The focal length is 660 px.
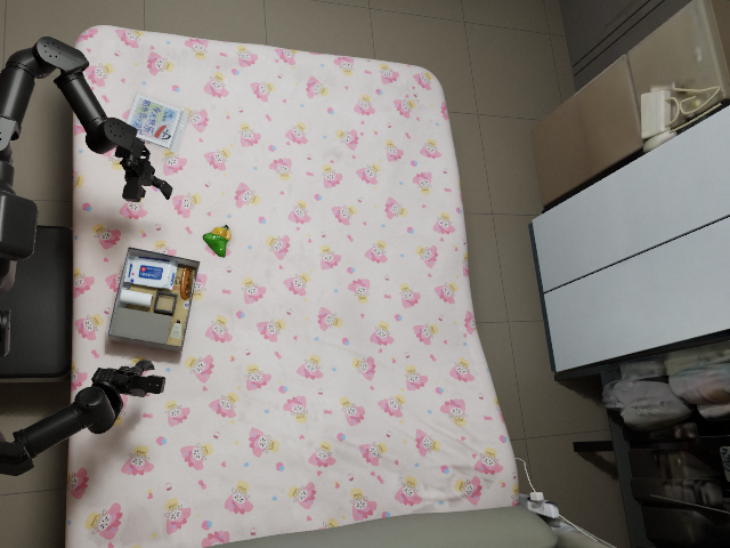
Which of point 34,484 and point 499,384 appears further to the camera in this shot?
point 499,384

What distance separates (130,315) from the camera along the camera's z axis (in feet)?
7.334

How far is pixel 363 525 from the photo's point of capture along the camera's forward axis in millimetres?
2213

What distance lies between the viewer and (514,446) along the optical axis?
3.322m

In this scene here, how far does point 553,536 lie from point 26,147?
8.670ft

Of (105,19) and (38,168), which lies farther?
(105,19)

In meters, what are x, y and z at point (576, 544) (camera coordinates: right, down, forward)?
(0.703, 0.897, 2.203)

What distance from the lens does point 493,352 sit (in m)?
3.418

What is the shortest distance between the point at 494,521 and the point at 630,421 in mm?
907

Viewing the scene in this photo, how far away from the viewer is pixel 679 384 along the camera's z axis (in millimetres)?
2613

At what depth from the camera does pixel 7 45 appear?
2978 millimetres

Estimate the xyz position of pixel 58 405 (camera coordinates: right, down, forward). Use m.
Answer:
(-1.237, 0.532, 2.678)

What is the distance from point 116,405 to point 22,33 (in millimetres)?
2062

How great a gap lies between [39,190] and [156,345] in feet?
3.707

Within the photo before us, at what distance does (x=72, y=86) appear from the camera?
72.94 inches

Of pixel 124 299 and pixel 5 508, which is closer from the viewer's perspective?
pixel 124 299

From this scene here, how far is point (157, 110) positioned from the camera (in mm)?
2457

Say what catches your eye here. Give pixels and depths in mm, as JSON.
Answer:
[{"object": "white wet wipes pack", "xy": [164, 270], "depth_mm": 2288}, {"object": "white paper roll", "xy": [143, 297], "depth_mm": 2235}]
